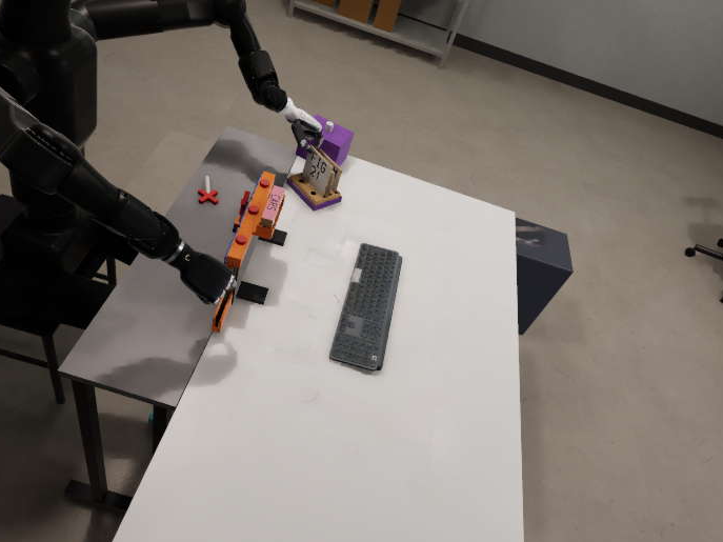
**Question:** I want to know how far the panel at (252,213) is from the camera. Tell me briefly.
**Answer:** Along the camera's viewing axis, the panel at (252,213) is 134 centimetres out.

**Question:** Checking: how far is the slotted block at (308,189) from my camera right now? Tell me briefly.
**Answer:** The slotted block at (308,189) is at a depth of 168 centimetres.

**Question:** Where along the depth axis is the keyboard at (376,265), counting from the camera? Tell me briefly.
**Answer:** In camera coordinates, the keyboard at (376,265) has a depth of 157 centimetres.

